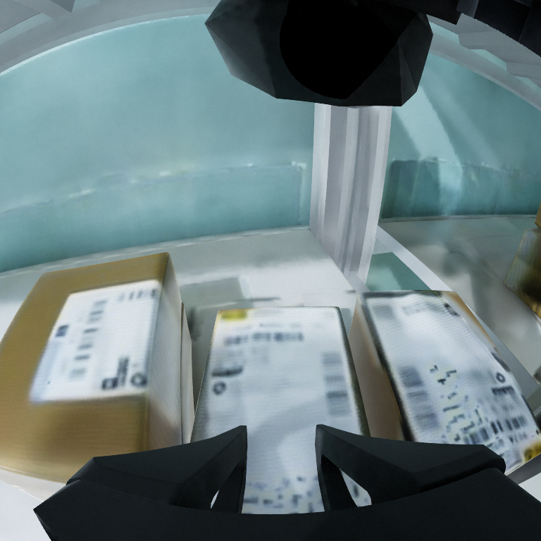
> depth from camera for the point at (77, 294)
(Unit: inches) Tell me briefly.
Estimated at 5.5 inches.
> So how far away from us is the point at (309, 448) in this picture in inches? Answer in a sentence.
That's 3.8 inches.
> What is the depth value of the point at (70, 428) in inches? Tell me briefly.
About 2.8 inches.
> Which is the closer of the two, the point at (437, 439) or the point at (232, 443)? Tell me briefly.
the point at (232, 443)
